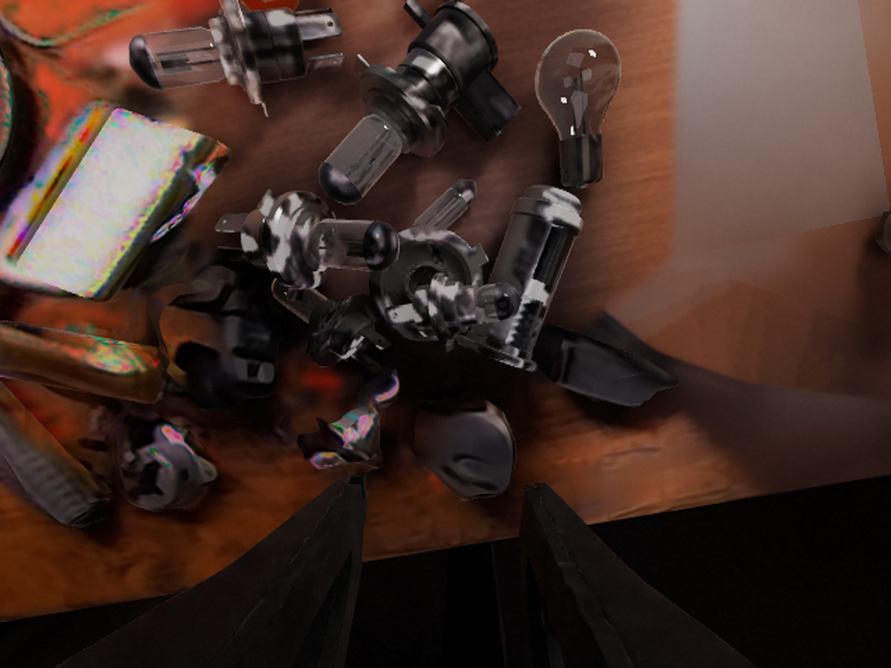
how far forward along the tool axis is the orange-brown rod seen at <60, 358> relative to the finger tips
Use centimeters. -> About 7.7 centimeters
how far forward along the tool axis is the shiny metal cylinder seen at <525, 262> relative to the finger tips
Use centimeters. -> About 8.5 centimeters
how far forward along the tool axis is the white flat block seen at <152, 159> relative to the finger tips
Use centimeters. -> About 11.3 centimeters
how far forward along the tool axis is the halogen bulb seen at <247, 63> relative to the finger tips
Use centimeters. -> About 10.3 centimeters
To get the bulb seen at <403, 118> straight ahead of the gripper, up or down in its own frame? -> Up
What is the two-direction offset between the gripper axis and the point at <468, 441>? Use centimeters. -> Right by 0.6 centimeters and down by 3.7 centimeters
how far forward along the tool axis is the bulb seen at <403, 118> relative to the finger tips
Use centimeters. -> About 9.4 centimeters
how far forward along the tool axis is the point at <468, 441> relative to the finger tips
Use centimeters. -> About 7.1 centimeters
